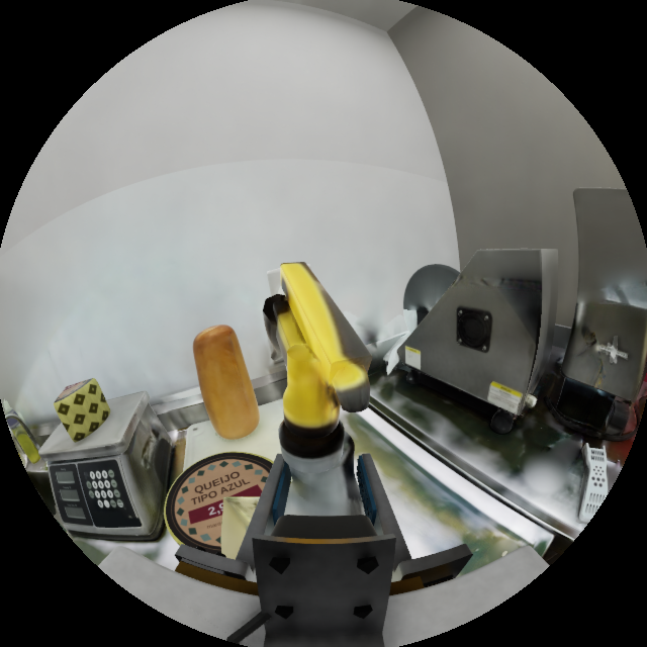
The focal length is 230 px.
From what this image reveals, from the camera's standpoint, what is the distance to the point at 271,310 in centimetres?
12.2

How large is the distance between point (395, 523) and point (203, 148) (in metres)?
0.774

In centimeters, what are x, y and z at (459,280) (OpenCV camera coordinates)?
(27.6, -8.7, 40.3)

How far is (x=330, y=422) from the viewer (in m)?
0.093

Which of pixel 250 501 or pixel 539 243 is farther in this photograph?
pixel 539 243

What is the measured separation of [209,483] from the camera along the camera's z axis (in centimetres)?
24.6

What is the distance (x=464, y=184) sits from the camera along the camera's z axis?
2.507 feet

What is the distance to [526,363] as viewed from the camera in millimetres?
291

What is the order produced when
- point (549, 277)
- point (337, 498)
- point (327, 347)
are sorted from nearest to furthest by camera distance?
1. point (327, 347)
2. point (337, 498)
3. point (549, 277)

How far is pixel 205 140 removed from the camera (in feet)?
1.429

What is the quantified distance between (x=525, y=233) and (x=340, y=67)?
1018 mm

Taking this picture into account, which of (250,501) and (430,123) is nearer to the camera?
(250,501)

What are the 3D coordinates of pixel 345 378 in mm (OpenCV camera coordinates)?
(7, 18, 73)

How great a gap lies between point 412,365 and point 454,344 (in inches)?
6.71

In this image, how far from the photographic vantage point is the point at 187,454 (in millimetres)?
411

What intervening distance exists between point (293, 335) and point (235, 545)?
1.001 ft

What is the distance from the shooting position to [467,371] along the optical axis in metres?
0.425
